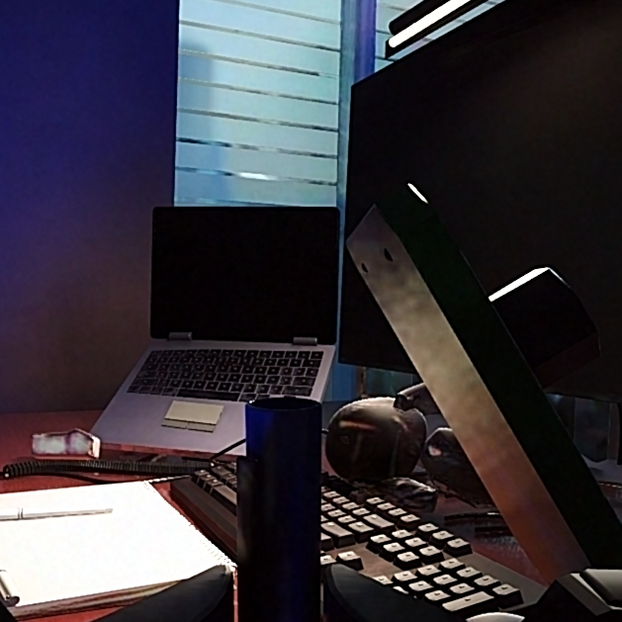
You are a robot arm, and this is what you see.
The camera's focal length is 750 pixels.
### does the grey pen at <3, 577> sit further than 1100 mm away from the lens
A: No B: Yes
A

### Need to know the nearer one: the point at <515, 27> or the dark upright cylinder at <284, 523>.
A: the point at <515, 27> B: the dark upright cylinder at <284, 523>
B

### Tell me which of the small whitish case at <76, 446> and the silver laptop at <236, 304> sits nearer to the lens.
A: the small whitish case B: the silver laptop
A

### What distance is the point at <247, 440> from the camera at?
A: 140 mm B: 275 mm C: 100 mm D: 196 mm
C

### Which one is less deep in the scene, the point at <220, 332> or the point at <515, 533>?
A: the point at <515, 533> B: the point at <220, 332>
A

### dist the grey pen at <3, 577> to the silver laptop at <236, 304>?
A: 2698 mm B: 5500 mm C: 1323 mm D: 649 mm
D

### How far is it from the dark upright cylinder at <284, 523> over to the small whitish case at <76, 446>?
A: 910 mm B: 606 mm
A

